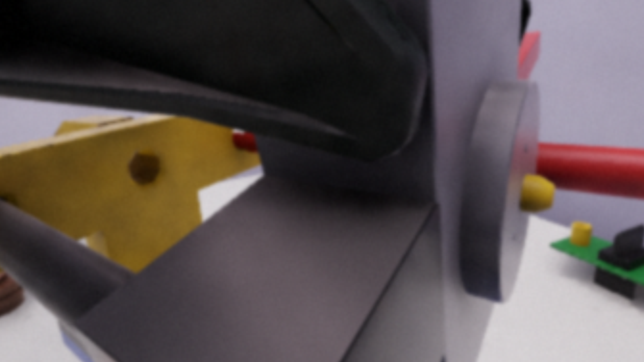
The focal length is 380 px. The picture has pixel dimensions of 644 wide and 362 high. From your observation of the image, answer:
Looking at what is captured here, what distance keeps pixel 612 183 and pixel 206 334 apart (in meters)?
0.10

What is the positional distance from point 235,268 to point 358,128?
0.02 meters

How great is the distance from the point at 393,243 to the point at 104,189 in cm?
11.1

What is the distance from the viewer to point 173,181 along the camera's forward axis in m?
0.14

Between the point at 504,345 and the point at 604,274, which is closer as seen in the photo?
the point at 504,345

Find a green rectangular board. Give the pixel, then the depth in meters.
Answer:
(621, 272), 0.314 meters

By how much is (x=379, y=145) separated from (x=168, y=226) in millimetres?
123

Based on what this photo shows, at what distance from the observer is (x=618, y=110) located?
0.44 metres

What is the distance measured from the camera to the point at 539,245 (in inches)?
15.84

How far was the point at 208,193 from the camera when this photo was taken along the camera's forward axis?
57.6cm

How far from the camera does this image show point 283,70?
4.1cm

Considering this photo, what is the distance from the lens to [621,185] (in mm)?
101

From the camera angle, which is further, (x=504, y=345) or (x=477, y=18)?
(x=504, y=345)

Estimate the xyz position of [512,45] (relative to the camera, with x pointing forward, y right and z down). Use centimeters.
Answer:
(7.4, 3.3, -2.5)

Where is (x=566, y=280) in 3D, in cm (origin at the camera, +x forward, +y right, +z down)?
(34.8, 19.1, 7.8)

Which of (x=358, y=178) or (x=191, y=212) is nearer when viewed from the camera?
(x=358, y=178)

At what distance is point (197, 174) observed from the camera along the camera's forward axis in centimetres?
15.1

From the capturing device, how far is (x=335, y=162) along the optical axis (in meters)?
0.05
